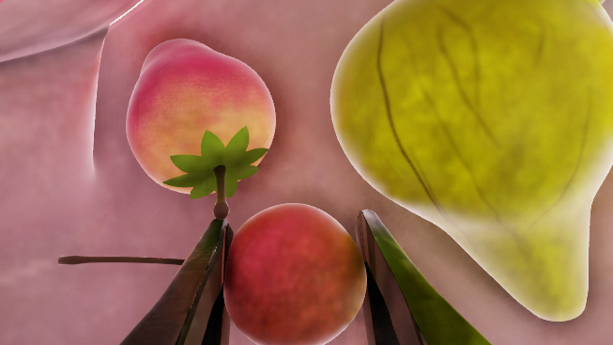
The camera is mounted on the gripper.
**Question:** How much reach is still needed along the approach axis to get level with the pink-yellow fruit located at (183, 129)? (Unit: mm)
**Answer:** Around 17 millimeters forward.

**Question:** The pink-yellow fruit located at (183, 129) sideways from the fingers: how far? (Unit: mm)
**Answer:** 33 millimeters left, more or less.

